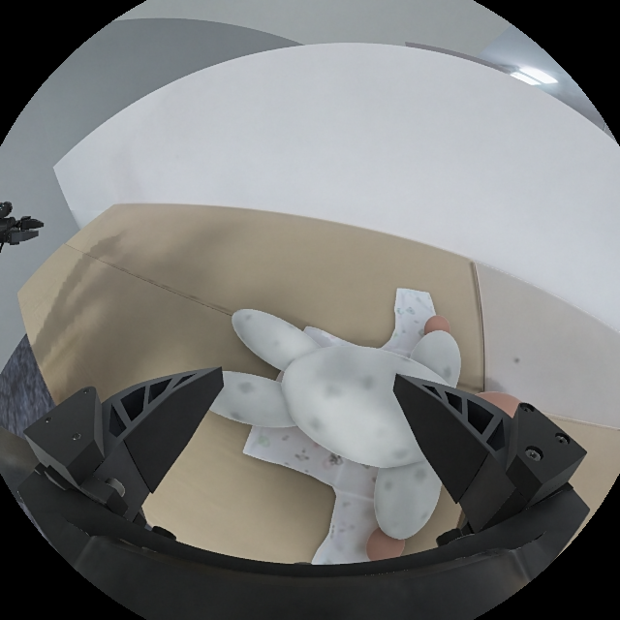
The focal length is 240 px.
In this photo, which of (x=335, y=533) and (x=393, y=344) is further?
(x=393, y=344)

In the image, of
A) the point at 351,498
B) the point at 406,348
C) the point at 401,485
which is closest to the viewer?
the point at 401,485

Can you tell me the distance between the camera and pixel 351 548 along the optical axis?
19.4 centimetres

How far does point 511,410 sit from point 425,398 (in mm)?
243

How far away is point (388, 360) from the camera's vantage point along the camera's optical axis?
0.267m

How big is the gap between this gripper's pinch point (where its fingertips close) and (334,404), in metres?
0.136

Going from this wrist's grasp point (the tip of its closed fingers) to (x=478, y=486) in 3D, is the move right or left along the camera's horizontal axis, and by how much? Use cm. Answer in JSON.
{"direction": "right", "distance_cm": 5.1}

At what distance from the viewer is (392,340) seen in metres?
0.394

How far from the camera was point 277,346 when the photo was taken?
1.047 feet

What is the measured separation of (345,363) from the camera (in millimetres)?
265

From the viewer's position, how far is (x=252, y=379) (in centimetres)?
29.2

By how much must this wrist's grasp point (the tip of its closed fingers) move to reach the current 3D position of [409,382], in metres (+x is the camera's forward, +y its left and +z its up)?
(-0.017, -0.046, 0.009)

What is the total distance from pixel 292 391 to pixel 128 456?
228mm

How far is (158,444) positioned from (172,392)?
0.065ft

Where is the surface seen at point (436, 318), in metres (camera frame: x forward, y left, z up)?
(0.370, -0.214, -0.014)

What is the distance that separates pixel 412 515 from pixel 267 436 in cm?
21.4

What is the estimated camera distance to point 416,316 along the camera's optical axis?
0.427 m

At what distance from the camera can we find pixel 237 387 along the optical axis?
10.96 inches

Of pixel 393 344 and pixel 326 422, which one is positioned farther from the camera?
pixel 393 344

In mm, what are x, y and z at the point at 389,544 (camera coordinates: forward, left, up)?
(169, -90, -266)

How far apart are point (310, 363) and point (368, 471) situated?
17.1 centimetres

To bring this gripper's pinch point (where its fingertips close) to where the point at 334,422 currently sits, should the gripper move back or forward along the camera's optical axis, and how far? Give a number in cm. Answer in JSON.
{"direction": "forward", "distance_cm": 11.4}

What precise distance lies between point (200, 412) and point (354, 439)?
18.2cm

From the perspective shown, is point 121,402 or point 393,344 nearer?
point 121,402

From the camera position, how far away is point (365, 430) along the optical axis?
8.64 inches

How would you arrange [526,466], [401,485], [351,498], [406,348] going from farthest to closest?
[406,348], [351,498], [401,485], [526,466]

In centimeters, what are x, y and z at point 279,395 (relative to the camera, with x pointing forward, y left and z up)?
(27.6, 3.7, -10.3)
